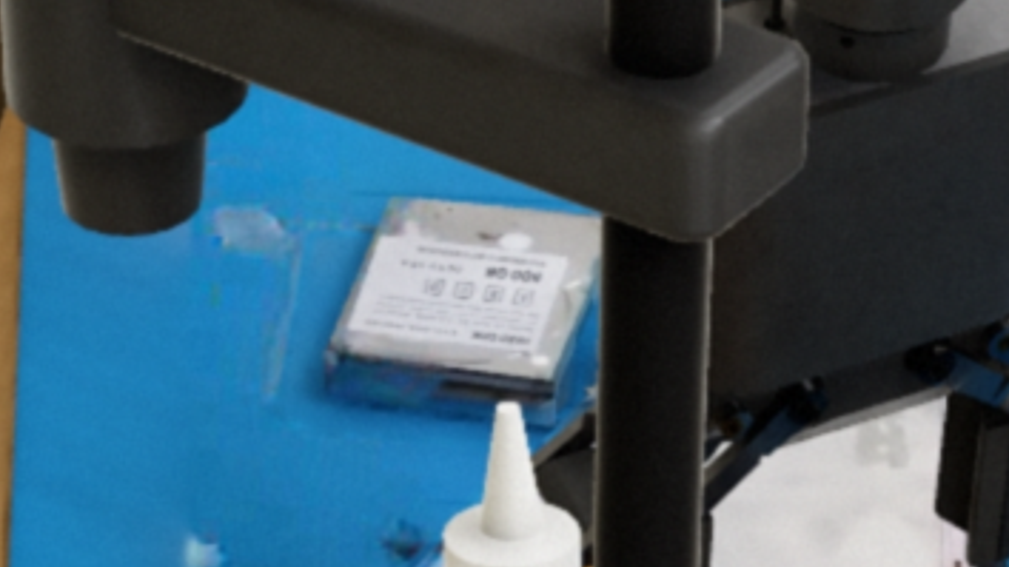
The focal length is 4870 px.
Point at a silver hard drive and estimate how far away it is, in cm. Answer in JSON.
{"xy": [460, 292], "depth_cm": 149.6}
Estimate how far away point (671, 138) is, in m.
0.85
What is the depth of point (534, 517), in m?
1.05
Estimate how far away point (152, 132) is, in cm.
93.3
